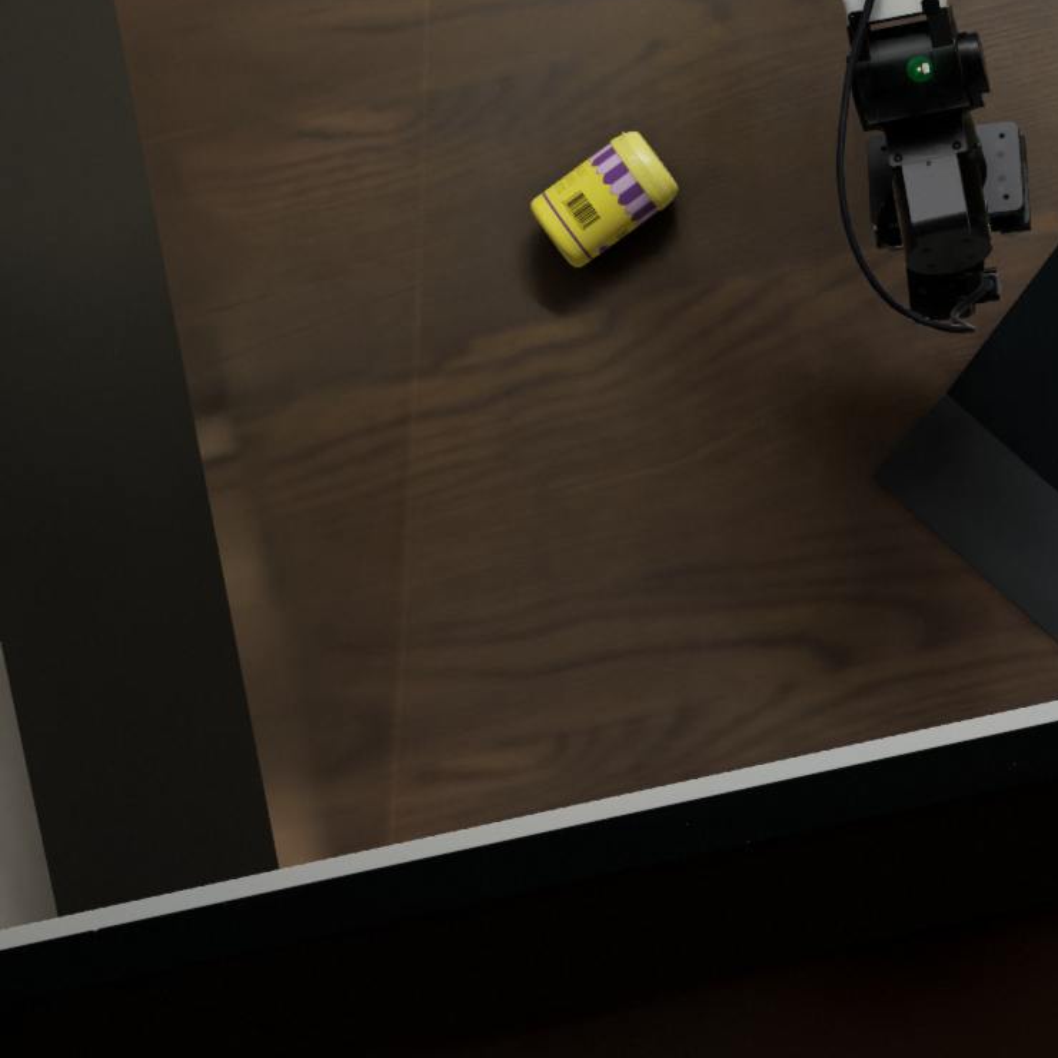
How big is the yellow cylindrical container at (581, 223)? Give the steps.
Real size ≈ 9.3 cm
Edge pixels: (550, 239), (658, 158)
Size in the image = √((658 - 550)² + (239 - 158)²) = 135 px
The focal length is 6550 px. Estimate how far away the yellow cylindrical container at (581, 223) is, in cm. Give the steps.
Distance from the camera = focal length × real size / size in the image = 6550 × 9.3 / 135 = 451.2 cm
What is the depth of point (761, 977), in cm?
411.1
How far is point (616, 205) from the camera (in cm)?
453.2
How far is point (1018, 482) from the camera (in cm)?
452.5
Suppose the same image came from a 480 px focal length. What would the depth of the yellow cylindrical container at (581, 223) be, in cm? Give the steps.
Distance from the camera = focal length × real size / size in the image = 480 × 9.3 / 135 = 33.1 cm
